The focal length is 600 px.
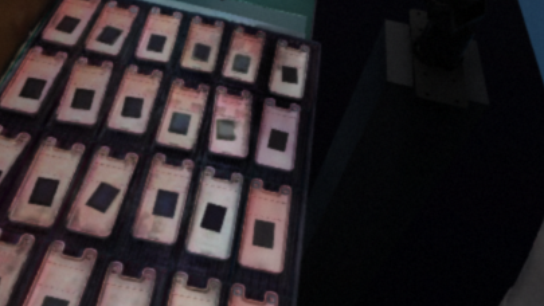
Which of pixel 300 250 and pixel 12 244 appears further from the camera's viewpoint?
pixel 300 250

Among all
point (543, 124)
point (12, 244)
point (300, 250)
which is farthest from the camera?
point (543, 124)

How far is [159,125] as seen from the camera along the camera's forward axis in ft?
2.177

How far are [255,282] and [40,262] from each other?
194 mm

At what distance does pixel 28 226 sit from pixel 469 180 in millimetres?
1445

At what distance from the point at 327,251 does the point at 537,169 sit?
1.004 m

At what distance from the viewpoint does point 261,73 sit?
2.474 ft

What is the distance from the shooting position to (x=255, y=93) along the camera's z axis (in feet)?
2.391

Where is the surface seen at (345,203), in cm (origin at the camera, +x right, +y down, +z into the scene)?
(12.0, 8.2, 101.9)

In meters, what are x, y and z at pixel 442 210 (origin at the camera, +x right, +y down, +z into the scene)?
(0.455, 0.150, 1.676)

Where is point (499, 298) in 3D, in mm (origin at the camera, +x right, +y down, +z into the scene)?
(544, 348, 1536)

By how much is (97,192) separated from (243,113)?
197mm

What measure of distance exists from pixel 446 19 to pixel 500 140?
4.059ft

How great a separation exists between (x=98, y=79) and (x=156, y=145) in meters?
0.115

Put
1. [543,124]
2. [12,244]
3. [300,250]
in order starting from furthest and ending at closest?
[543,124] → [300,250] → [12,244]

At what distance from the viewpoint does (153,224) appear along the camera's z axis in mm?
578

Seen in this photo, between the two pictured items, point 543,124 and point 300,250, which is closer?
point 300,250

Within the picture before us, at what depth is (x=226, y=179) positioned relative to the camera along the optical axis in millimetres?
634

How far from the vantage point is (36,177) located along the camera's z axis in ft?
1.908

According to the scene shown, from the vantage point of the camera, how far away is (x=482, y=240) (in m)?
1.639

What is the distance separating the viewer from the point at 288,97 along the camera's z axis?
0.728 m

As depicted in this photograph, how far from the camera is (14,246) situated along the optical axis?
530mm
